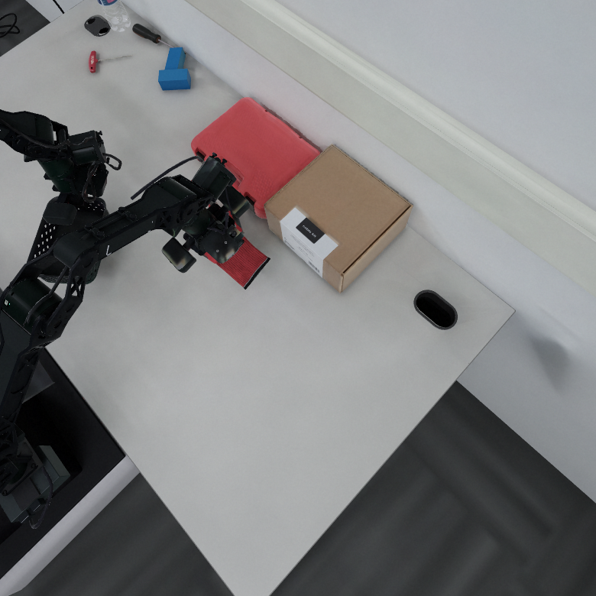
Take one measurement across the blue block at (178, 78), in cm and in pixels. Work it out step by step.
Actual size ≈ 8.9 cm
Edges: (158, 80), (190, 78)
Size in the image = sqrt((190 - 158)^2 + (80 - 78)^2) = 32 px
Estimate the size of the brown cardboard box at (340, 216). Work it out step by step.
Actual size ≈ 25.5 cm
Edges: (297, 174), (379, 254)
Size in the image = sqrt((379 - 297)^2 + (254 - 174)^2) = 115 px
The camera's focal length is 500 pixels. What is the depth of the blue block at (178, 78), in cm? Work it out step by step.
Depth = focal length * actual size / size in the image = 500 * 8.9 / 32 = 139.1 cm
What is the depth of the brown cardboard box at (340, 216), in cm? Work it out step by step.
Depth = focal length * actual size / size in the image = 500 * 25.5 / 115 = 110.9 cm
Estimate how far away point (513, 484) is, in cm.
157.4
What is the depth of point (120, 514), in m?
1.632
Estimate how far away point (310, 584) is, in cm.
151.1
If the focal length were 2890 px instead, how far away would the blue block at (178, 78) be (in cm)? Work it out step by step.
Depth = focal length * actual size / size in the image = 2890 * 8.9 / 32 = 803.8 cm
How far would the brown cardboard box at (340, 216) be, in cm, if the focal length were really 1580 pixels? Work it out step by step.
Depth = focal length * actual size / size in the image = 1580 * 25.5 / 115 = 350.3 cm
